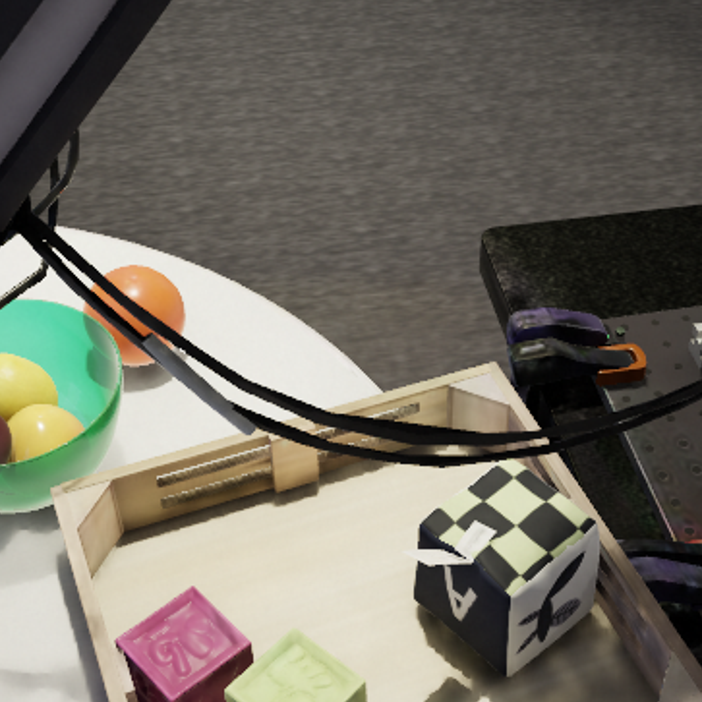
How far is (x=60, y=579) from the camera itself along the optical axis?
77.2 cm

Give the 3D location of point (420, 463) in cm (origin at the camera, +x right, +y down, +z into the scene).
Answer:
(2.9, 4.6, 50.8)

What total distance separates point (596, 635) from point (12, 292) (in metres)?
0.388

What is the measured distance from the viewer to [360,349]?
2491mm

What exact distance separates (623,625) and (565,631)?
0.034 m

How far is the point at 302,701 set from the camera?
64.0 cm

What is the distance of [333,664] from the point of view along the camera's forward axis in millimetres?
657

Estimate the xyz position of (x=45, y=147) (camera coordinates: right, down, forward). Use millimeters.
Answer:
(-95, -63, 394)

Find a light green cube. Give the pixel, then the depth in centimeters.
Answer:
[296,677], 65.1 centimeters

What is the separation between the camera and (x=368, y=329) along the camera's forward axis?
8.311ft

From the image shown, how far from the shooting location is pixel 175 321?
88.3 cm

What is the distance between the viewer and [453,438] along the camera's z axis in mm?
497

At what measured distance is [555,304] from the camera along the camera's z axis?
101.4 cm
